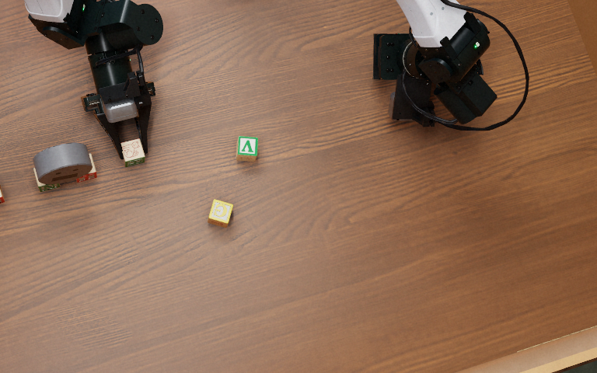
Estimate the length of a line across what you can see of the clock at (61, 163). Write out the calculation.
Physical size: about 7.5 cm
Endpoints: (35, 170), (89, 156)
Size in the image = sqrt((89 - 35)^2 + (170 - 156)^2) = 56 px
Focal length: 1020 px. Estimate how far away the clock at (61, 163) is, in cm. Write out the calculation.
Distance = focal length * physical size / size in the image = 1020 * 7.5 / 56 = 136.6 cm
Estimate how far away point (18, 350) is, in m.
1.404
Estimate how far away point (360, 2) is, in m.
1.621
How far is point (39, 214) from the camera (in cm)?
145.7
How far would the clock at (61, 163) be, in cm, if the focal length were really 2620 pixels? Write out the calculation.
Distance = focal length * physical size / size in the image = 2620 * 7.5 / 56 = 350.9 cm
